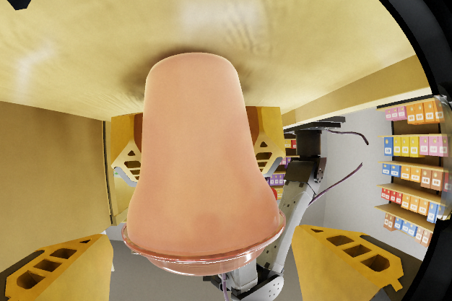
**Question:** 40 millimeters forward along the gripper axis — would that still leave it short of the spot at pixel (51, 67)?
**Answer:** No.

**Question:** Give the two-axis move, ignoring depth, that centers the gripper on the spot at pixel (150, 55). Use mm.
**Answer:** 23 millimeters to the left; 85 millimeters up.

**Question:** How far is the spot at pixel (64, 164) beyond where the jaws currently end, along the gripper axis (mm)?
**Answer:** Roughly 87 millimeters.

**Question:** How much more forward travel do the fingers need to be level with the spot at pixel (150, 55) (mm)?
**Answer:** Roughly 31 millimeters.

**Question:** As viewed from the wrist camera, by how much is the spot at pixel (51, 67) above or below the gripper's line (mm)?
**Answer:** 88 millimeters up.

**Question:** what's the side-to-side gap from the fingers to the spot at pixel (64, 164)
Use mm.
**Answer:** 135 millimeters to the left.

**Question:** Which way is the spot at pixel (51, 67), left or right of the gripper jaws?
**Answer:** Left.

